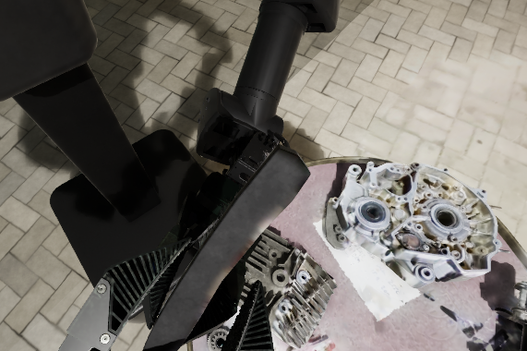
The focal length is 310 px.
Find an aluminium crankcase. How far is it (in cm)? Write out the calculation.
Pixel: (414, 212)
Opposite edges: (396, 273), (447, 170)
Size in the image = sqrt((447 - 396)**2 + (273 - 170)**2) = 115 px
Actual size ~ 20.1 cm
Distance = focal length * actual size / size in the image = 310 * 20.1 / 115 = 54.2 cm
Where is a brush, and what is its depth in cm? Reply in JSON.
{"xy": [175, 320], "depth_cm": 22.4}
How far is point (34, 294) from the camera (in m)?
1.379
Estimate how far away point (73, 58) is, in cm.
38.5
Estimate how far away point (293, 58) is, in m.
0.483
